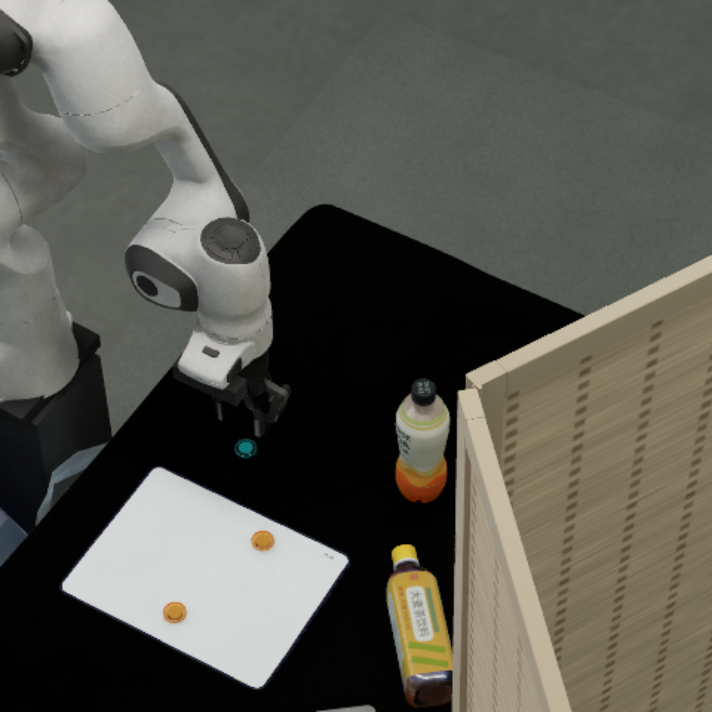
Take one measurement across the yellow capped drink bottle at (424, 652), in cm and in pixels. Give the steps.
Physical size ≈ 19.2 cm
Opposite edges: (405, 557), (435, 705)
Size in pixels = √((435 - 405)² + (705 - 557)²) = 151 px
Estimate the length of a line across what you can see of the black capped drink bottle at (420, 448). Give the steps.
Physical size ≈ 5.6 cm
Opposite edges: (399, 448), (444, 448)
Size in pixels = 444 - 399 = 45 px
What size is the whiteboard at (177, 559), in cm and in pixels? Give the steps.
Physical size ≈ 29.9 cm
Opposite edges: (106, 523), (308, 626)
Size in pixels = √((308 - 106)² + (626 - 523)²) = 227 px
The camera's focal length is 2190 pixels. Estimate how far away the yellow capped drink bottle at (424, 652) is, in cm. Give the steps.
Depth = focal length × physical size / size in pixels = 2190 × 19.2 / 151 = 278.5 cm
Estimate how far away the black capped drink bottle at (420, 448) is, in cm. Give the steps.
Depth = focal length × physical size / size in pixels = 2190 × 5.6 / 45 = 272.5 cm
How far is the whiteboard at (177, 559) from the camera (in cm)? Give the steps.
Depth = focal length × physical size / size in pixels = 2190 × 29.9 / 227 = 288.5 cm
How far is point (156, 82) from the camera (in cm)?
253.8
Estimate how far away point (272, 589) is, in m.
2.718
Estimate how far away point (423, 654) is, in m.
2.587
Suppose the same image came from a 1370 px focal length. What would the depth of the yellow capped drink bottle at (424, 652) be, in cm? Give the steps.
Depth = focal length × physical size / size in pixels = 1370 × 19.2 / 151 = 174.2 cm
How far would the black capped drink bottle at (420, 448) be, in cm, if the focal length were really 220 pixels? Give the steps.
Depth = focal length × physical size / size in pixels = 220 × 5.6 / 45 = 27.4 cm
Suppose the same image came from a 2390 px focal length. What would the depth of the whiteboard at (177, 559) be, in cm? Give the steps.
Depth = focal length × physical size / size in pixels = 2390 × 29.9 / 227 = 314.8 cm
